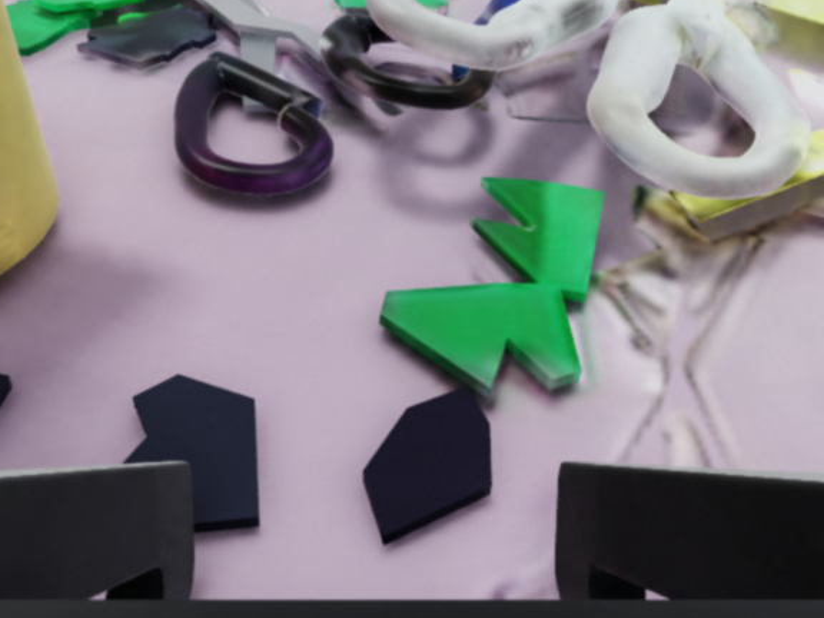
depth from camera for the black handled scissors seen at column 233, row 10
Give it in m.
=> 0.228
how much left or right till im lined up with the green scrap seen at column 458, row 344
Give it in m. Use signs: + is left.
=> -0.013
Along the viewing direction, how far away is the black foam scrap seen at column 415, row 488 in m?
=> 0.111
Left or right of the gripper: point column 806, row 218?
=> right
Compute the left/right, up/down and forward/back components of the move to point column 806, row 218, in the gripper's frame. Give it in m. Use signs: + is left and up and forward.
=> (-0.082, 0.028, 0.068)
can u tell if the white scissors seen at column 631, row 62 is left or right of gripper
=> right
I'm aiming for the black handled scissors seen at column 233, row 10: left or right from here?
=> left
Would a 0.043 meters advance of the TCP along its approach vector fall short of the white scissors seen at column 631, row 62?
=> yes
